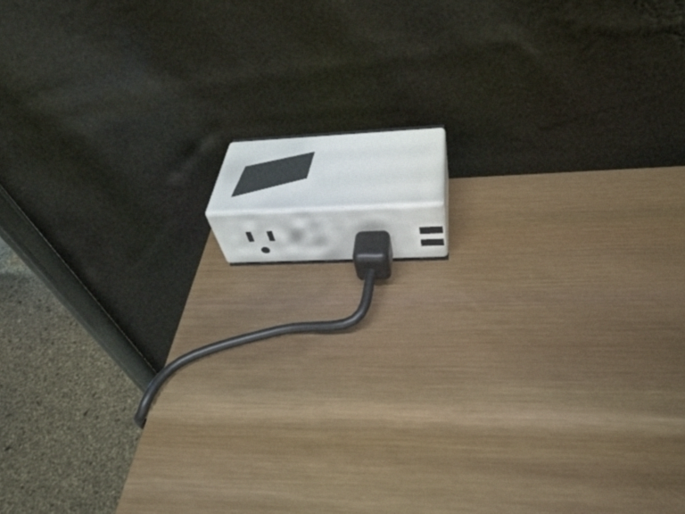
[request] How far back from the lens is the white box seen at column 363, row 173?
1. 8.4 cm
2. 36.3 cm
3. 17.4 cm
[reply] 2.
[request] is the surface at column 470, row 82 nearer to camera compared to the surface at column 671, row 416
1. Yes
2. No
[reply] 2.
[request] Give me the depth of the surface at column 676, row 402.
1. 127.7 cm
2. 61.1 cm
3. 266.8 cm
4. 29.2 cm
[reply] 4.
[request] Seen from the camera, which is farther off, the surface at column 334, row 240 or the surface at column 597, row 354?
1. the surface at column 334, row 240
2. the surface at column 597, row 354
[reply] 1.
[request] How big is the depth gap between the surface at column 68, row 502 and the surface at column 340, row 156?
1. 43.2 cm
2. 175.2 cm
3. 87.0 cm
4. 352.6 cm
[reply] 3.
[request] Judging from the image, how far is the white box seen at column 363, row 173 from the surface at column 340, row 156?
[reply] 2.2 cm
